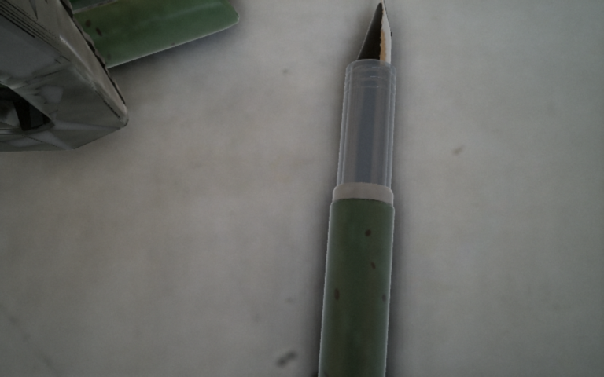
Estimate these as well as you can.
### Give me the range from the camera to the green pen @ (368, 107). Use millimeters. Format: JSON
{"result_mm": 118}

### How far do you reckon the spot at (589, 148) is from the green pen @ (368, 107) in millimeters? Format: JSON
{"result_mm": 44}

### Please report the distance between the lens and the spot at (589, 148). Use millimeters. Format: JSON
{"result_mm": 121}

